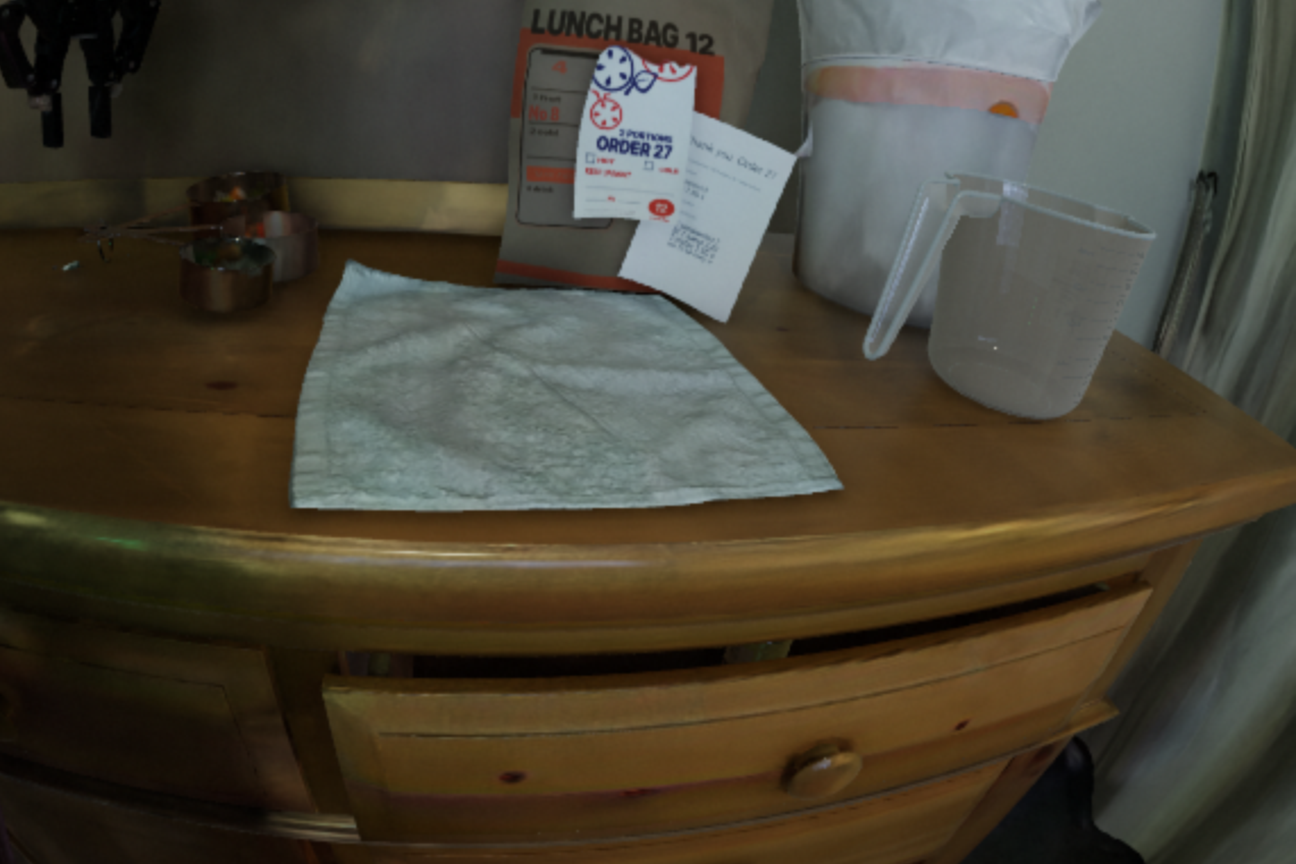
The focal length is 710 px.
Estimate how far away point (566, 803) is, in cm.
32.9
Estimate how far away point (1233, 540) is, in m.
0.66
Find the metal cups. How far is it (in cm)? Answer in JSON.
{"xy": [280, 241], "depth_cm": 42.9}
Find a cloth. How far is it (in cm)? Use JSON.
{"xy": [600, 379], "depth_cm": 34.6}
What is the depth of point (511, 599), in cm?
23.3
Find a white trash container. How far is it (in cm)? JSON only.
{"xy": [995, 12], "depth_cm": 36.2}
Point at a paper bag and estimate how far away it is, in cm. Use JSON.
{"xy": [700, 191], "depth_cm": 44.9}
